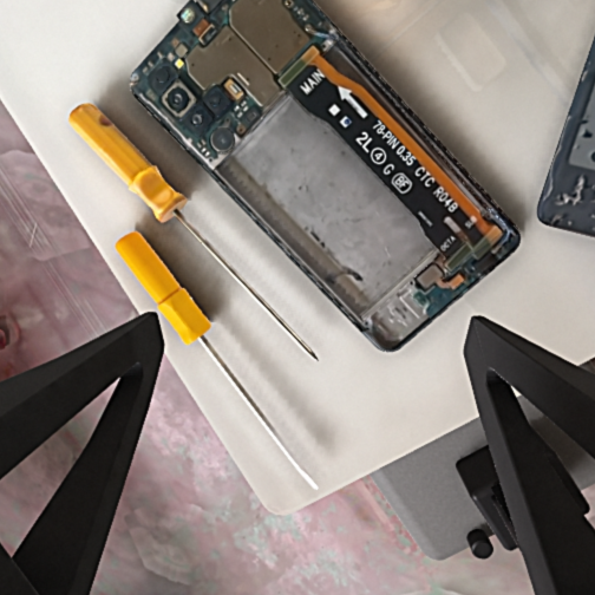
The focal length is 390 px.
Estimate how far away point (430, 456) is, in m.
0.733
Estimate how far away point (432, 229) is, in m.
0.150
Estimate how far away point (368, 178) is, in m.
0.155
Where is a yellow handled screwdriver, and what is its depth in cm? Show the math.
Position in the image: (163, 195)
Edge pixels: (75, 108), (318, 361)
Apparent span = sqrt((318 - 75)**2 + (361 - 108)**2) = 351 px
Physical span ~ 13.7 cm
Distance = focal length * physical span / apparent span = 390 * 13.7 / 351 = 15.2 cm
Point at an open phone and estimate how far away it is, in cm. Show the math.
Position in the image: (321, 125)
Edge pixels: (184, 6), (458, 299)
Apparent span = sqrt((458 - 184)**2 + (299 - 6)**2) = 401 px
Physical span ~ 15.5 cm
Distance = focal length * physical span / apparent span = 390 * 15.5 / 401 = 15.1 cm
